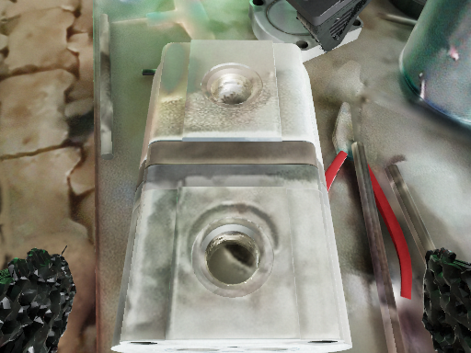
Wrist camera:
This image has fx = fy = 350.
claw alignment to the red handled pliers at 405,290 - 98 mm to the right and 80 mm down
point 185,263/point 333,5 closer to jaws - point 185,263
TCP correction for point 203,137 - 17 mm to the left and 17 mm up
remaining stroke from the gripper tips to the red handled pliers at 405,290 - 91 mm
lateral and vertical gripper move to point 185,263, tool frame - 21 mm to the left and 18 mm down
